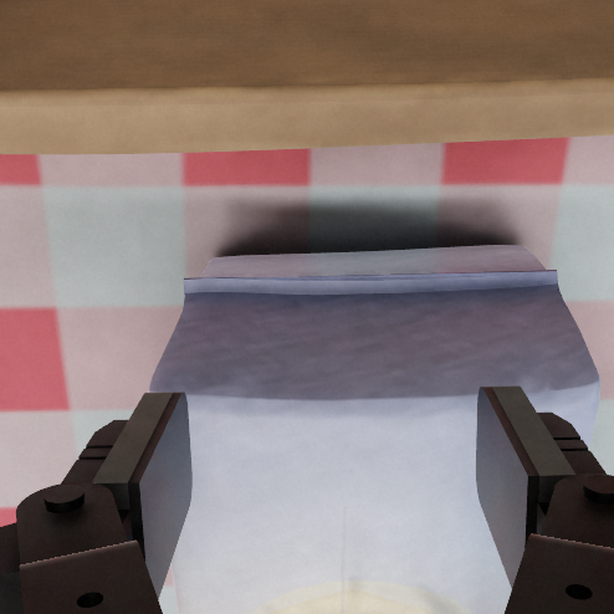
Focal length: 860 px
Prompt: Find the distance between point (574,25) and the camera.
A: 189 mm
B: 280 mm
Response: A

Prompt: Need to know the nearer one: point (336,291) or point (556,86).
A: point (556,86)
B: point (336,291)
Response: A

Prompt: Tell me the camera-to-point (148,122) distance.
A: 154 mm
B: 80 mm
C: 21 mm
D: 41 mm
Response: A

